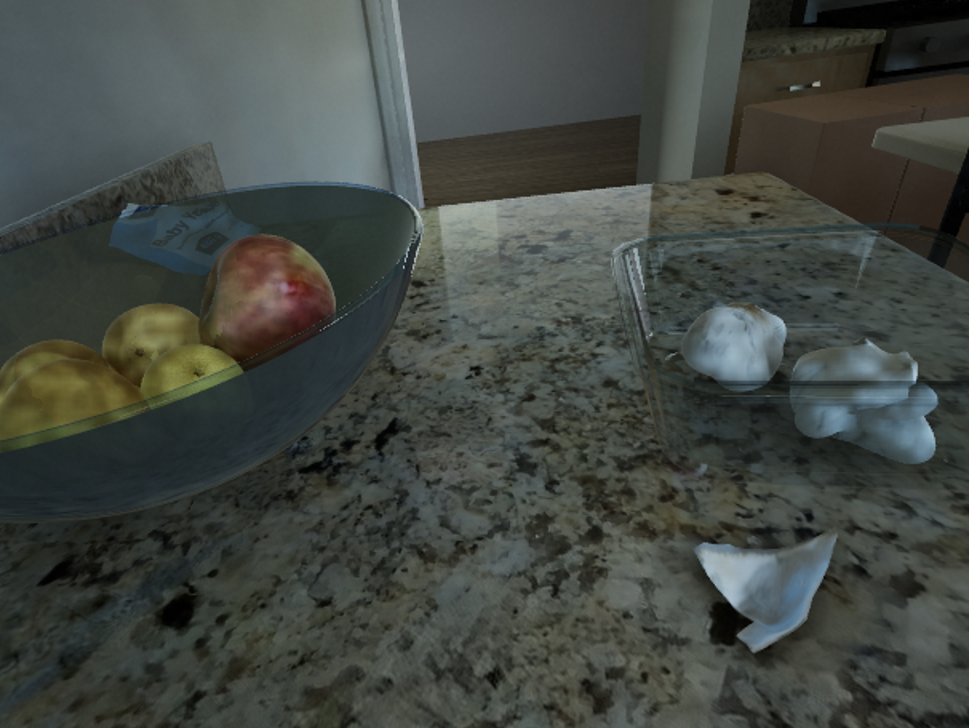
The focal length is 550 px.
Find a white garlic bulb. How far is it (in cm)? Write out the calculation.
Pixel: (752, 343)
Opposite edges: (683, 341), (785, 341)
Size in the image = 785 − 683 = 102 px
Physical size ≈ 5.2 cm
Distance = focal length × physical size ÷ size in the image = 550 × 5.2 ÷ 102 = 28.0 cm
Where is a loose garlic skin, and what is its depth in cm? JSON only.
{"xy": [773, 600], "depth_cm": 19.1}
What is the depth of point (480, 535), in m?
0.234
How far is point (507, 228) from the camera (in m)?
0.563
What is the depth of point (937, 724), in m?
0.155
